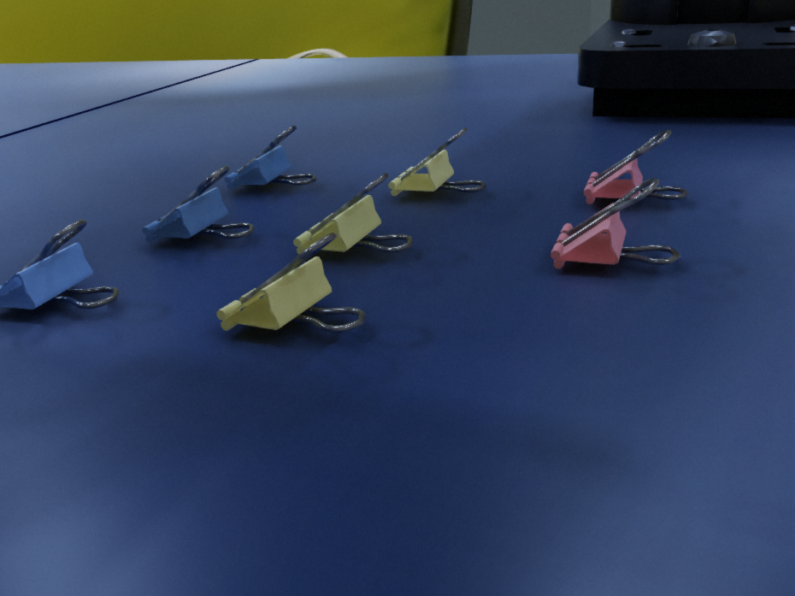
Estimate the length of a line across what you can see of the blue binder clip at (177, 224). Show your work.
True size ≈ 1.7 cm
Edge pixels: (145, 238), (224, 205)
Size in the image = √((224 − 145)² + (238 − 205)²) = 86 px
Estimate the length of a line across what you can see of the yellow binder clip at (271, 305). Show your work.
True size ≈ 1.7 cm
Edge pixels: (220, 324), (329, 285)
Size in the image = √((329 − 220)² + (324 − 285)²) = 116 px
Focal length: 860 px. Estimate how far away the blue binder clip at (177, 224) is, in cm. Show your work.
Depth = focal length × true size ÷ size in the image = 860 × 1.7 ÷ 86 = 17.0 cm
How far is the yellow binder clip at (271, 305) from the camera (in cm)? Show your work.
Depth = focal length × true size ÷ size in the image = 860 × 1.7 ÷ 116 = 12.6 cm
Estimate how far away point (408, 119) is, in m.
0.263
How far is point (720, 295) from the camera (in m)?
0.123
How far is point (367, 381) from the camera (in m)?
0.105
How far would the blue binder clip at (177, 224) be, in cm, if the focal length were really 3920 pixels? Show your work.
Depth = focal length × true size ÷ size in the image = 3920 × 1.7 ÷ 86 = 77.5 cm
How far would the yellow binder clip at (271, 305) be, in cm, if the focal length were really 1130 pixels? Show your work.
Depth = focal length × true size ÷ size in the image = 1130 × 1.7 ÷ 116 = 16.6 cm
